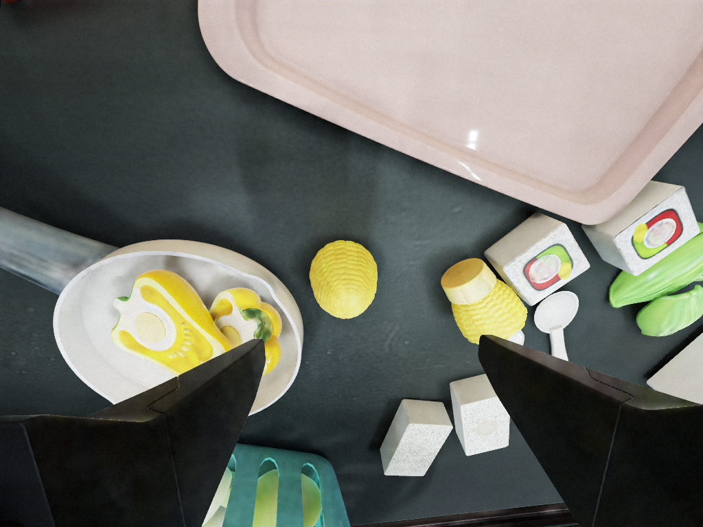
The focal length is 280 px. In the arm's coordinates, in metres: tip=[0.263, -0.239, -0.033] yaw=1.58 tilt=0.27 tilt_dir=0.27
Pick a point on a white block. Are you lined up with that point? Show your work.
White block: pixel (527, 254)
Spot straight below the gripper: (363, 306)
Error right in the picture ≈ 0.089 m
Error up in the picture ≈ 0.017 m
Picture right, in the arm's axes = (cos(yaw), sin(yaw)) = (cos(1.58), sin(1.58)) = (-0.009, 1.000)
Picture up, in the arm's axes = (-sin(yaw), cos(yaw)) = (-1.000, -0.009)
Move = error right · picture right + error up · picture up = 0.089 · (-0.009, 1.000) + 0.017 · (-1.000, -0.009) = (-0.018, 0.089) m
New position = tip + move = (0.263, -0.239) + (-0.018, 0.089) = (0.245, -0.150) m
Length of the move = √((-0.018)² + 0.089²) = 0.091 m
Lined up (within 0.02 m)? 0.091 ≥ 0.02, so no
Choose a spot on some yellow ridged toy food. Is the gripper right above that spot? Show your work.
Yellow ridged toy food: pixel (347, 263)
Spot straight below the gripper: (363, 306)
Error right in the picture ≈ -0.006 m
Error up in the picture ≈ 0.018 m
Picture right, in the arm's axes = (cos(yaw), sin(yaw)) = (cos(1.58), sin(1.58)) = (-0.009, 1.000)
Picture up, in the arm's axes = (-sin(yaw), cos(yaw)) = (-1.000, -0.009)
Move = error right · picture right + error up · picture up = -0.006 · (-0.009, 1.000) + 0.018 · (-1.000, -0.009) = (-0.018, -0.006) m
New position = tip + move = (0.263, -0.239) + (-0.018, -0.006) = (0.245, -0.245) m
Length of the move = √((-0.018)² + (-0.006)²) = 0.019 m
Lined up (within 0.02 m)? 0.019 < 0.02, so yes
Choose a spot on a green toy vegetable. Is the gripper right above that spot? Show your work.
Green toy vegetable: pixel (655, 317)
Spot straight below the gripper: (363, 306)
Error right in the picture ≈ 0.196 m
Error up in the picture ≈ -0.034 m
Picture right, in the arm's axes = (cos(yaw), sin(yaw)) = (cos(1.58), sin(1.58)) = (-0.009, 1.000)
Picture up, in the arm's axes = (-sin(yaw), cos(yaw)) = (-1.000, -0.009)
Move = error right · picture right + error up · picture up = 0.196 · (-0.009, 1.000) + (-0.034) · (-1.000, -0.009) = (0.032, 0.196) m
New position = tip + move = (0.263, -0.239) + (0.032, 0.196) = (0.295, -0.043) m
Length of the move = √(0.032² + 0.196²) = 0.199 m
Lined up (within 0.02 m)? 0.199 ≥ 0.02, so no
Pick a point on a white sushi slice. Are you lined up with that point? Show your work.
White sushi slice: pixel (620, 246)
Spot straight below the gripper: (363, 306)
Error right in the picture ≈ 0.141 m
Error up in the picture ≈ 0.020 m
Picture right, in the arm's axes = (cos(yaw), sin(yaw)) = (cos(1.58), sin(1.58)) = (-0.009, 1.000)
Picture up, in the arm's axes = (-sin(yaw), cos(yaw)) = (-1.000, -0.009)
Move = error right · picture right + error up · picture up = 0.141 · (-0.009, 1.000) + 0.020 · (-1.000, -0.009) = (-0.021, 0.141) m
New position = tip + move = (0.263, -0.239) + (-0.021, 0.141) = (0.242, -0.098) m
Length of the move = √((-0.021)² + 0.141²) = 0.143 m
Lined up (within 0.02 m)? 0.143 ≥ 0.02, so no
